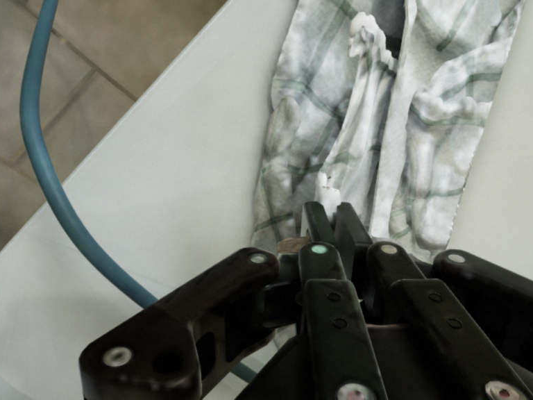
1. In the wrist camera image, what side-to-side and up-down translation aligns the tool tip with the cable located at (30, 92)? Tell me briefly.
Shift 13.9 cm to the left and 4.4 cm up.
2. how far do I still have to push forward to be even with the cable located at (30, 92)
Tell me briefly.
The cable located at (30, 92) is 6.4 cm ahead.
